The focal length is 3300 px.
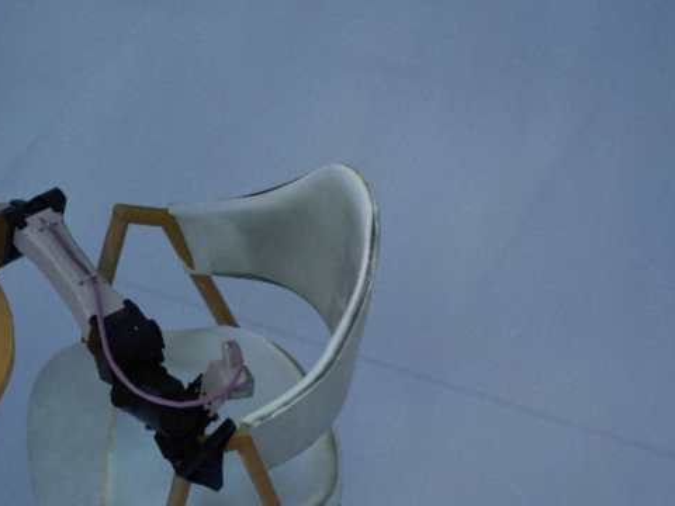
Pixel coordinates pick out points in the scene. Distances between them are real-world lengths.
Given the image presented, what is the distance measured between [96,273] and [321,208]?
1.623 ft

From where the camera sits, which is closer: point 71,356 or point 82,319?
point 82,319

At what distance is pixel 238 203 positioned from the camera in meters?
4.719

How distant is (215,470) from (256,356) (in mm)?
481

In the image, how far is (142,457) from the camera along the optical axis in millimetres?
4646

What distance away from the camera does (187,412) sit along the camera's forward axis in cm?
420.6

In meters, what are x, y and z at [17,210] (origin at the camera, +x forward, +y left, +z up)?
(4.295, 0.416, 0.056)

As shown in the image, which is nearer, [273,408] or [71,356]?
[273,408]

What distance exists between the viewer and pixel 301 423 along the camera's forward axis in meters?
4.459

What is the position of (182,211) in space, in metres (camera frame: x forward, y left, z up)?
(4.731, 0.223, 0.059)

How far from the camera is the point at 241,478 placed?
461.3 cm

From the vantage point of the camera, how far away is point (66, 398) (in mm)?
4738

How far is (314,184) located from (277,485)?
1.393 ft

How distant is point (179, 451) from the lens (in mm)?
4307

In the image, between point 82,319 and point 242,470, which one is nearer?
point 82,319

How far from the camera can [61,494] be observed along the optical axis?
4596 millimetres

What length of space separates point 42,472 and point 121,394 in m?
0.420

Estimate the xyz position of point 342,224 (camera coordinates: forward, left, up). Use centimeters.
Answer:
(460.1, -0.7, 4.0)

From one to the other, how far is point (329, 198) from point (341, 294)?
0.443ft

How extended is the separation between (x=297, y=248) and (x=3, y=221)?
578 mm

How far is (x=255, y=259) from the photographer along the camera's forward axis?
478.4 centimetres
